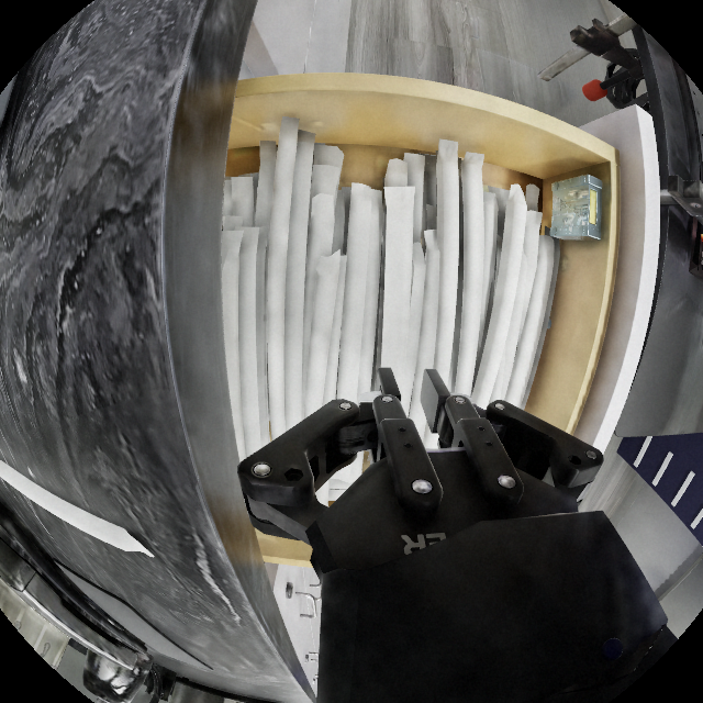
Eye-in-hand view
(1) Estimate depth: the wrapped straw at (399, 244). Answer in centimetres. A rough figure will do. Answer in JSON.
Solution: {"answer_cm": 17}
(2) How far from the wrapped straw at (399, 244) is the spot at pixel (229, 369) (centimetres)? A rough figure will do. Answer in JSON.
Solution: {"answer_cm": 13}
(3) Compared with the spot at pixel (202, 275), is the spot at pixel (660, 369) farther from the camera? Answer in JSON.
Solution: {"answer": true}
(4) What's the depth to the spot at pixel (168, 104) (centimetres)? A rough figure will do. Answer in JSON.
Solution: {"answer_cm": 5}
(5) Which is closest to the camera between the spot at pixel (422, 60) and the spot at pixel (334, 566)? Answer in JSON.
Solution: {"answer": "spot at pixel (334, 566)"}
(6) is the spot at pixel (679, 442) closer than 47cm to the camera
Answer in JSON.
Solution: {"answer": false}
(7) how far apart the spot at pixel (422, 60) and the spot at pixel (660, 369)
Answer in centimetres. A rough figure will do. Answer in JSON.
Solution: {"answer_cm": 111}
(8) How far is the spot at pixel (229, 369) from where the picture was taken (centimetres)? A rough figure will do. Answer in JSON.
Solution: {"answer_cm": 18}
